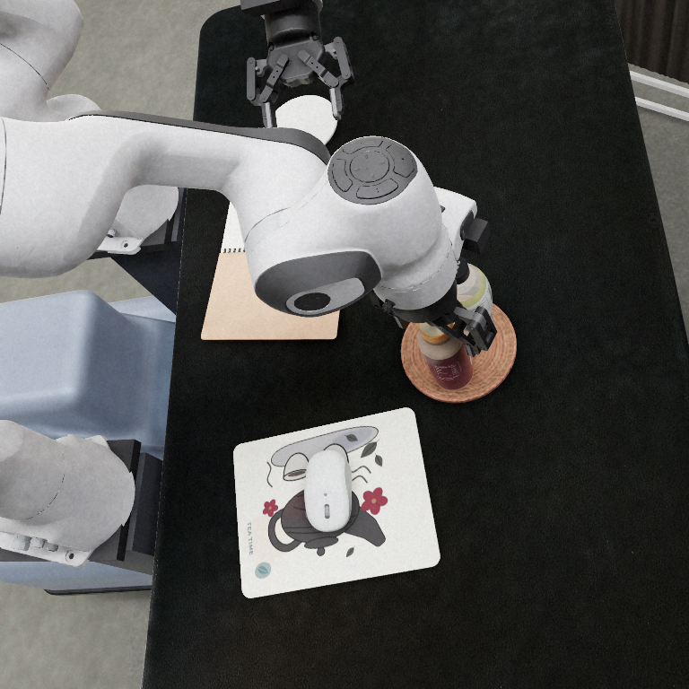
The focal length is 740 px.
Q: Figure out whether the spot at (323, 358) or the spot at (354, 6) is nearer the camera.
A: the spot at (323, 358)
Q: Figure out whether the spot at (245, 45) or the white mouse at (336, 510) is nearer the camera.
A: the white mouse at (336, 510)
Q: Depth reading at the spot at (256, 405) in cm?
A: 107.1 cm
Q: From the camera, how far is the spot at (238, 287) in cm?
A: 114.8 cm
